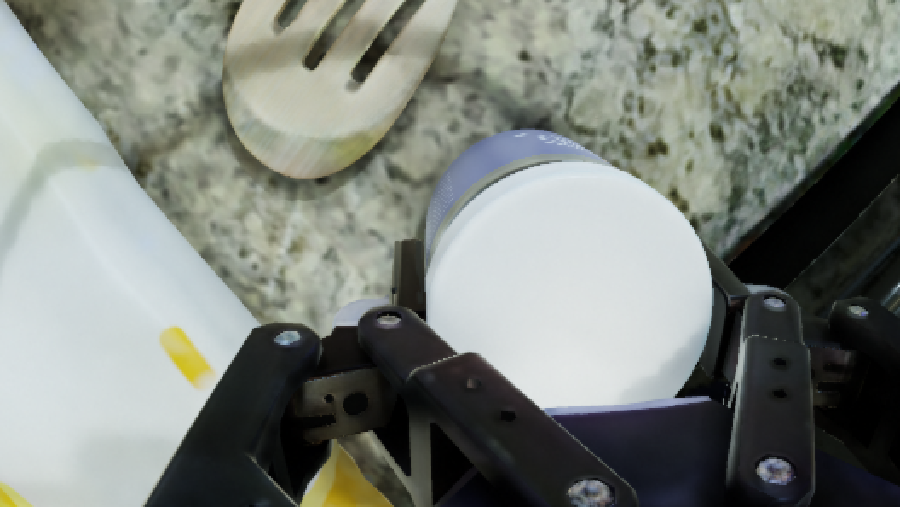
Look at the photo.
For alignment with the slotted wooden spatula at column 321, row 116, how should the TCP move across and up or down in its own frame?
0.063 metres to the left and 0.031 metres up to line up with the slotted wooden spatula.
Forward gap along the approach axis between gripper tips and the slotted wooden spatula?
Estimated 0.038 metres.
